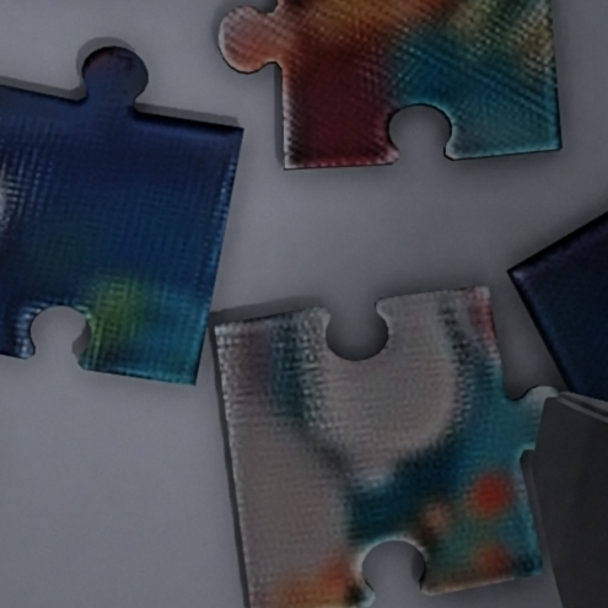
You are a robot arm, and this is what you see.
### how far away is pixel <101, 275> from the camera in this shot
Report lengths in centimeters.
19.7 centimeters

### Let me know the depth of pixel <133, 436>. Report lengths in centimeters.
19.9 centimeters

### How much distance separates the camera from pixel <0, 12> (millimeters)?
199 millimeters

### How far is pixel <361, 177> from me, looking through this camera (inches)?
7.9 inches

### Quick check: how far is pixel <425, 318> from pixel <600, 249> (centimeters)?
3.1 centimeters

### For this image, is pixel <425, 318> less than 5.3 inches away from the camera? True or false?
false

